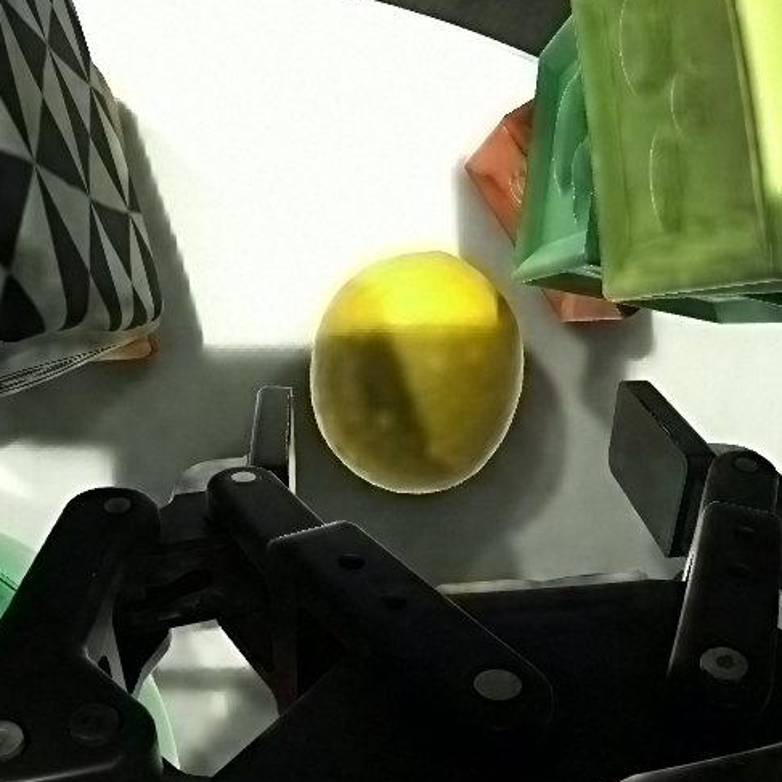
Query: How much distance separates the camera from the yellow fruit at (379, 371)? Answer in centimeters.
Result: About 17.6 centimeters.
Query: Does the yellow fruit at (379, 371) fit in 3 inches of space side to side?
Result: Yes.
